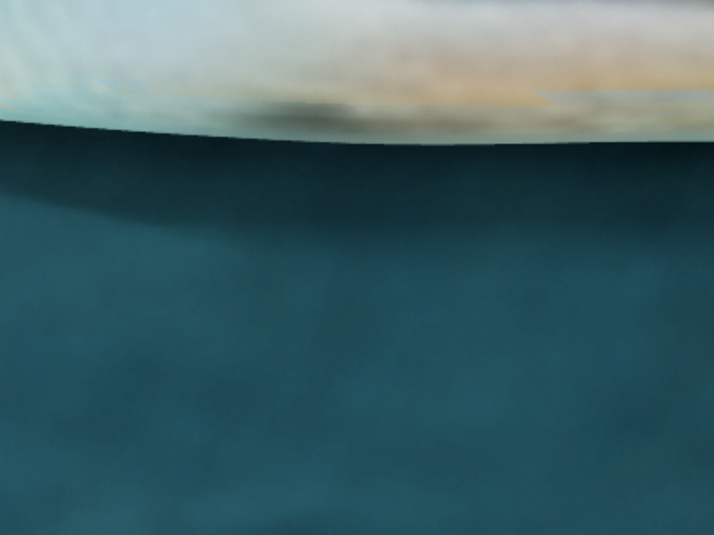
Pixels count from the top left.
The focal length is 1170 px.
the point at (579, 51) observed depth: 124 millimeters
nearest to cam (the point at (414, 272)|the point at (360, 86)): the point at (360, 86)
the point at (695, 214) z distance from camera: 167 millimeters
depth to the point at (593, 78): 126 millimeters
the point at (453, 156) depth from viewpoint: 165 millimeters
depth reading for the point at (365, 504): 171 millimeters
